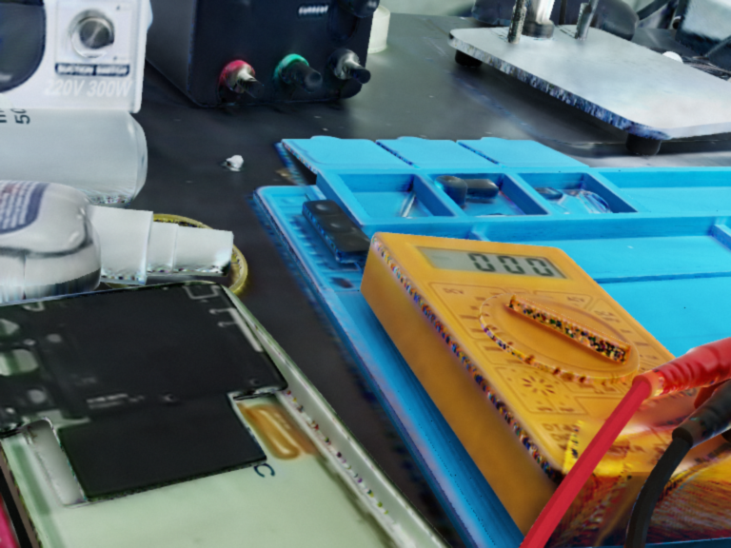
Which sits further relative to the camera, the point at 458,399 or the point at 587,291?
the point at 587,291

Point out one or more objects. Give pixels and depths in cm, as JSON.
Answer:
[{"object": "microscope", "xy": [631, 99], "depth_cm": 52.4}, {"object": "small black block", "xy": [343, 236], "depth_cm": 35.6}]

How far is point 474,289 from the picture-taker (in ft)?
0.970

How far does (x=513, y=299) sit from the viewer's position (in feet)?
0.931

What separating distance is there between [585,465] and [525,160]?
9.91 inches

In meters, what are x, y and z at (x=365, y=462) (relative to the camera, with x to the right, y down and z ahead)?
(0.000, 0.045, 0.251)

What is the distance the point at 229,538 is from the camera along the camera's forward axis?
230 mm

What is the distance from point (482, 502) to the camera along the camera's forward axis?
254mm

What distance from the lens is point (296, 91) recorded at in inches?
19.41

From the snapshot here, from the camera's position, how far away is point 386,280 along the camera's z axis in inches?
11.95

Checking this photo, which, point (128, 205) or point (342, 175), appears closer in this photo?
point (128, 205)

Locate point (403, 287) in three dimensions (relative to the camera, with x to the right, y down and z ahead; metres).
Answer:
(0.010, 0.004, 0.293)

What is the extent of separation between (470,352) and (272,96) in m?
0.258

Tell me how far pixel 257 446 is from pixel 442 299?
0.064m

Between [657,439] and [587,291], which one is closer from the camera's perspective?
[657,439]

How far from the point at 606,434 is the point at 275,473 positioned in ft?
0.258

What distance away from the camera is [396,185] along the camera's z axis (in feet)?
1.358

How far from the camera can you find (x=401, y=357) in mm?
307
